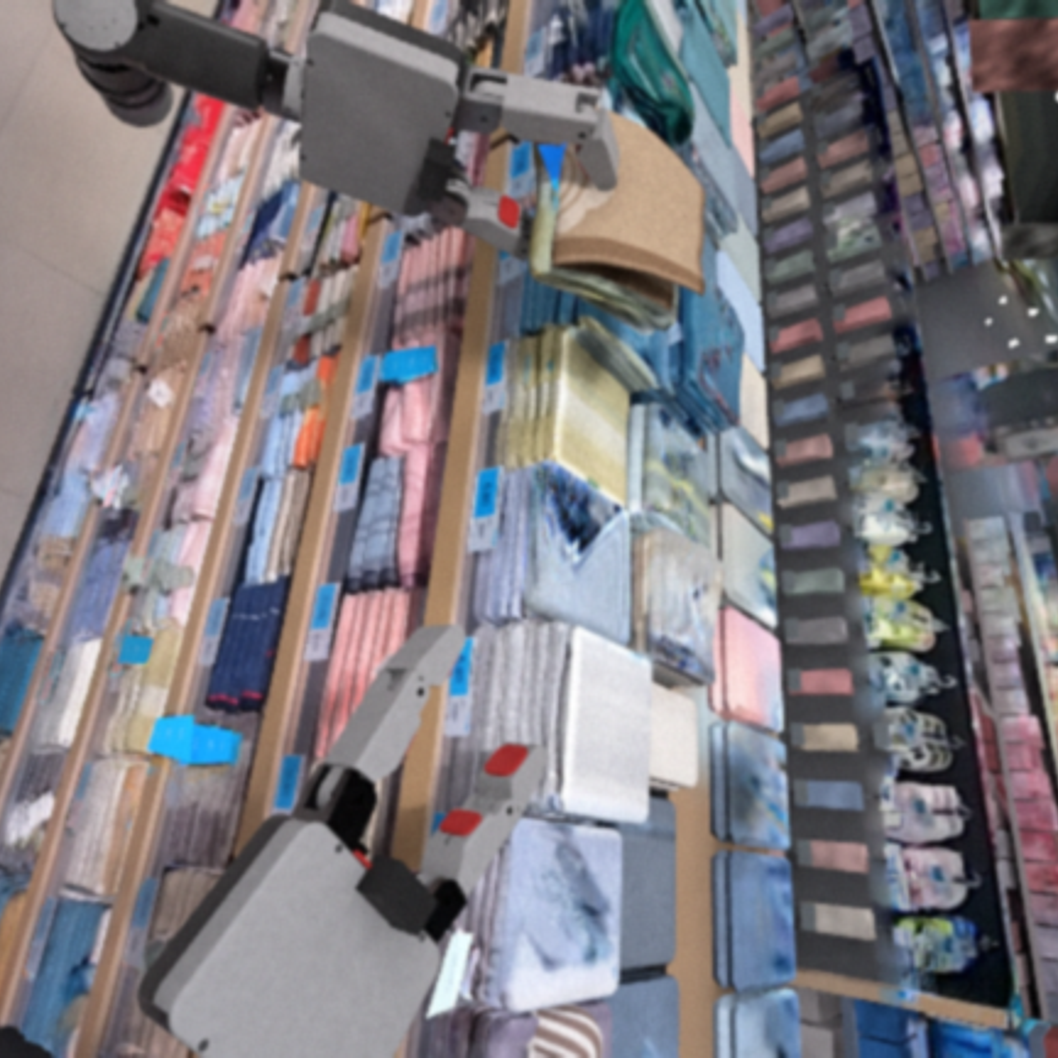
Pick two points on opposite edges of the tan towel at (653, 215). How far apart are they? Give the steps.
True size ≈ 14.5 cm
Edge pixels: (558, 179), (705, 235)
Size in pixels = sqrt((705 - 558)^2 + (235 - 179)^2) = 157 px
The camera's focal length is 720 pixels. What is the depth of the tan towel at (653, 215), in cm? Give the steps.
Depth = focal length * true size / size in pixels = 720 * 14.5 / 157 = 66.5 cm
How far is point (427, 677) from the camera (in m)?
0.481
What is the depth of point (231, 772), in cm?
93.6
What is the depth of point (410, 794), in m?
0.677
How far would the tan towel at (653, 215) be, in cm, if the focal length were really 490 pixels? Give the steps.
Depth = focal length * true size / size in pixels = 490 * 14.5 / 157 = 45.3 cm
